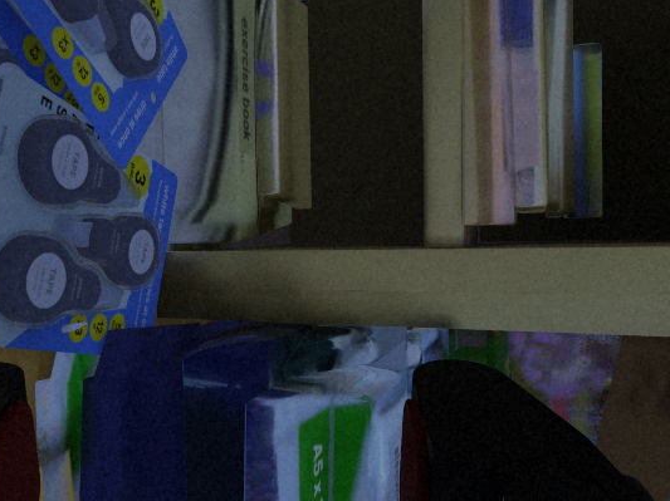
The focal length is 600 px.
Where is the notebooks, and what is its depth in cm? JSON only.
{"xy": [479, 146], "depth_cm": 36.6}
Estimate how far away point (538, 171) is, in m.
0.353
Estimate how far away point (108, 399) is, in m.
0.364
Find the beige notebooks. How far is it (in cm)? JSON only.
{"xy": [277, 96], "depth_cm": 45.2}
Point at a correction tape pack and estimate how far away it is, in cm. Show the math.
Location: (63, 235)
Edges: (44, 350), (94, 130)
Size in the image = sqrt((94 - 44)^2 + (350 - 130)^2) = 226 px
Real size: about 11.7 cm
Distance = focal length * real size / size in the image = 600 * 11.7 / 226 = 31.1 cm
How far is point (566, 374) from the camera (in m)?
0.516
